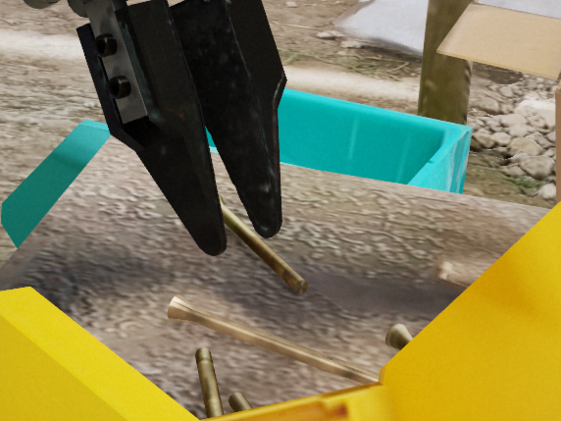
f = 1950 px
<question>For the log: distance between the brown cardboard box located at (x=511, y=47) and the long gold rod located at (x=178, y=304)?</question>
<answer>Roughly 14.2 centimetres.</answer>
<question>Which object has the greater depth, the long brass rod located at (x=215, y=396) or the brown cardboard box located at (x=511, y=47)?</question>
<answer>Farther: the brown cardboard box</answer>
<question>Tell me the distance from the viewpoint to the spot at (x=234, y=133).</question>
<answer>The depth is 46.4 centimetres.</answer>
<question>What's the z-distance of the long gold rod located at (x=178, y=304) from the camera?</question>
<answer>The long gold rod located at (x=178, y=304) sits about 59.3 centimetres away.</answer>
